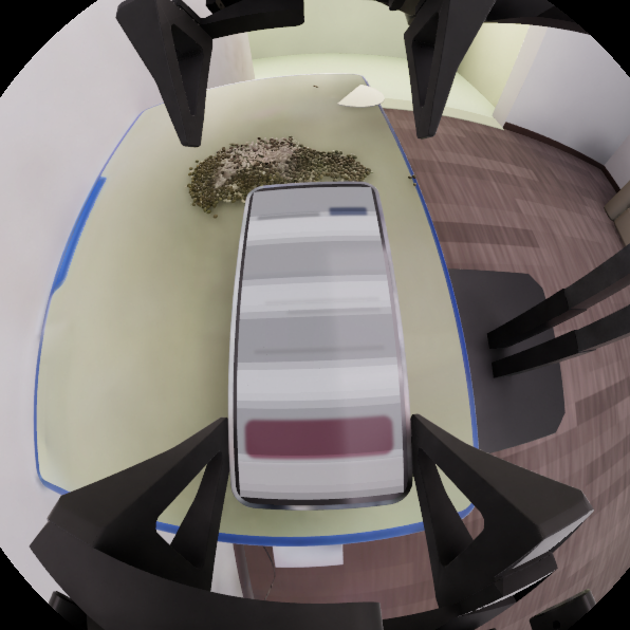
(1) the depth at the spot at pixel (414, 98) in centimetres? Answer in JSON.
Solution: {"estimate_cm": 9.2}
(2) What's the z-distance of the spot at pixel (368, 204) from the camera in centimetres? Answer in JSON.
Solution: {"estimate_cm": 13.6}
(3) the spot at pixel (291, 220) or the spot at pixel (380, 594) nearer to camera
Answer in JSON.
Solution: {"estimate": "spot at pixel (291, 220)"}
(4) whether the spot at pixel (485, 349) is farther from the viewer than the striped gray slab at (299, 282)
Answer in JSON.
Solution: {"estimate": true}
(5) Let me know the depth of the spot at pixel (204, 70). (in centimetres) Answer in JSON.
Solution: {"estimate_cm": 8.9}
(6) What's the 3D distance the spot at pixel (204, 70) to the striped gray slab at (299, 282) in centimetres? Answer in JSON.
Solution: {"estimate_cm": 12.4}
